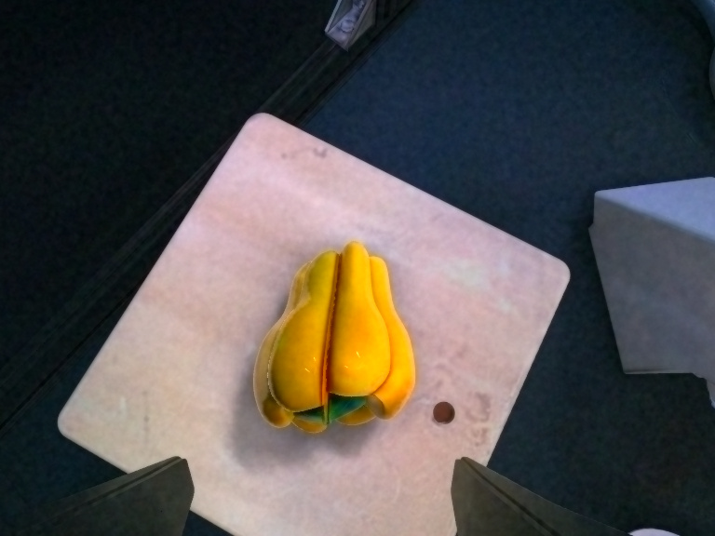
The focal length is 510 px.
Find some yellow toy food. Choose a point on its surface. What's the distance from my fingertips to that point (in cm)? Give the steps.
Where the fingertips would meet: pixel (321, 472), depth ≈ 11.0 cm
Yellow toy food: pixel (359, 333), depth ≈ 15.0 cm
Ahead = object depth - fingertip depth = 15.0 - 11.0 = 4.0 cm
Right of the fingertips ≈ 0.8 cm
Down from the fingertips ≈ -2.5 cm
Distance = √(ahead² + right² + down²) = √(4.0² + 0.8² + (-2.5)²) = 4.8 cm
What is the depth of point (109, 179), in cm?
25.5
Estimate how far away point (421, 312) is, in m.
0.201
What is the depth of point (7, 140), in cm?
19.3
